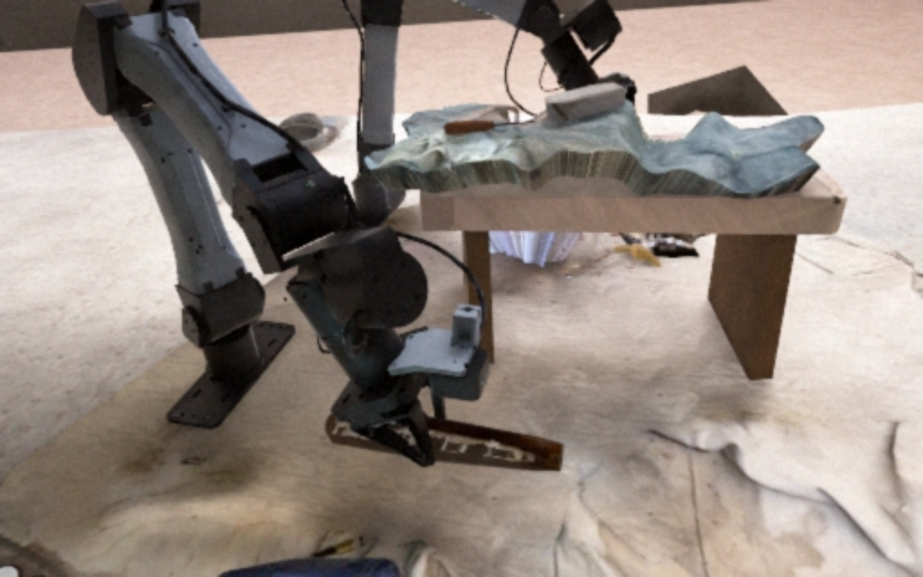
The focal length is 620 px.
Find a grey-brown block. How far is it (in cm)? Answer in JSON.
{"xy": [595, 101], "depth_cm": 69.3}
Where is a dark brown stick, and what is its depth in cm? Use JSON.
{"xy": [464, 446], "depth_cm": 55.2}
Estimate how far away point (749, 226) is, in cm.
63.8
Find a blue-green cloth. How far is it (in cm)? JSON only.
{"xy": [516, 152], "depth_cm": 62.3}
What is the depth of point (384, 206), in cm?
114.8
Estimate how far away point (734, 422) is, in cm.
65.2
